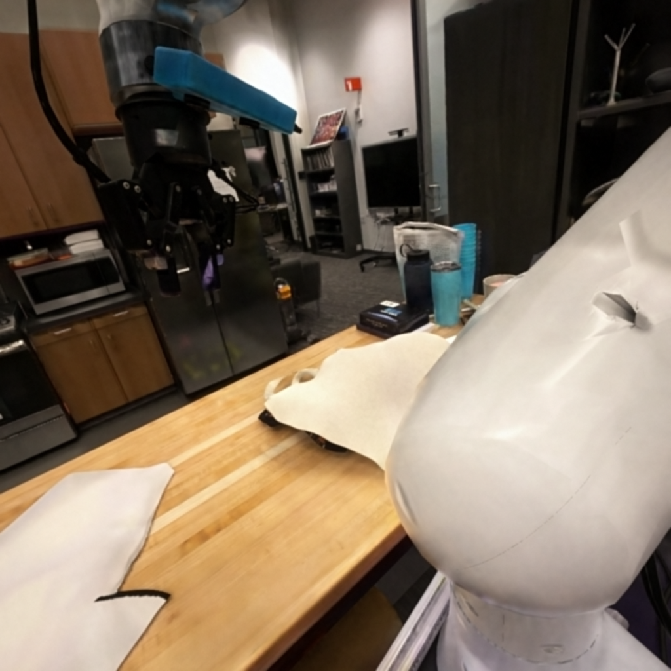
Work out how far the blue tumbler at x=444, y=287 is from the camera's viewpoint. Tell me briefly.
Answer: About 103.9 cm.
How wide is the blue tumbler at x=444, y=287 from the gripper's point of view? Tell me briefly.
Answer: I'd say 7.9 cm.
